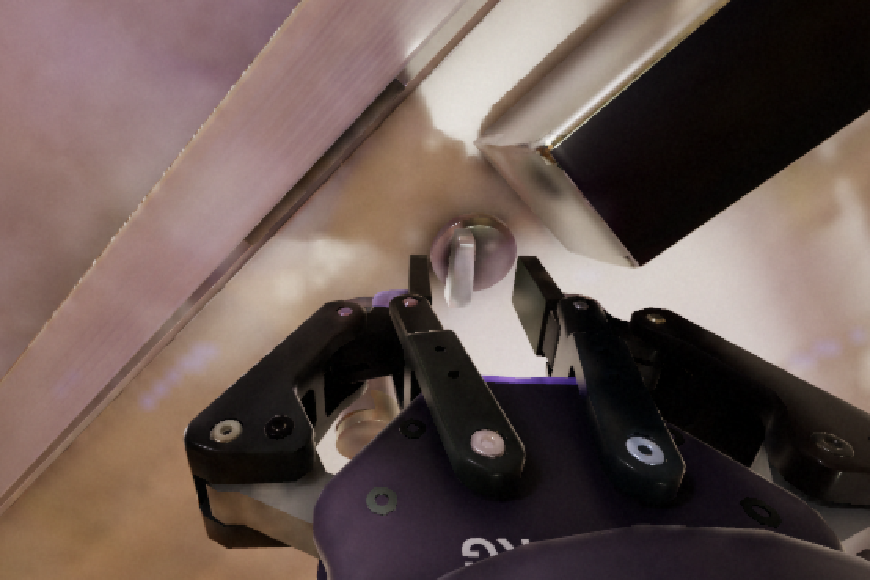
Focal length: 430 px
L/R offset to pixel [804, 305] from the tips?
A) left: 18.4 cm
B) right: 18.4 cm

B

Test item: indicate whether pixel [751, 332] is located left or right of the gripper.
A) left
B) right

B

How far must I push the gripper forward so the fingertips line up with pixel [804, 305]?
A) 4.8 cm
B) 3.3 cm

A

Would pixel [751, 332] remain out ahead of the end effector after it moves 3 cm forward?
A) Yes
B) No

A

From the hand camera, give pixel [751, 332]'s vertical offset from the gripper centerline.
A) up: 5.4 cm
B) down: 5.4 cm

B

